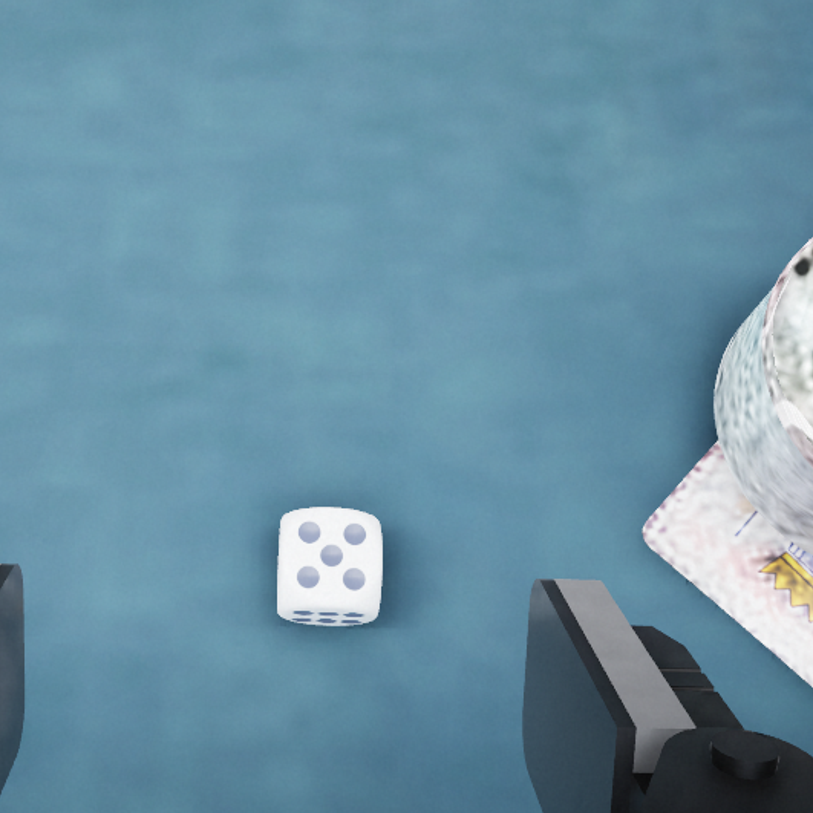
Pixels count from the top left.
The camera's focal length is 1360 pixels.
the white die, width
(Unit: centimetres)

1.7 cm.

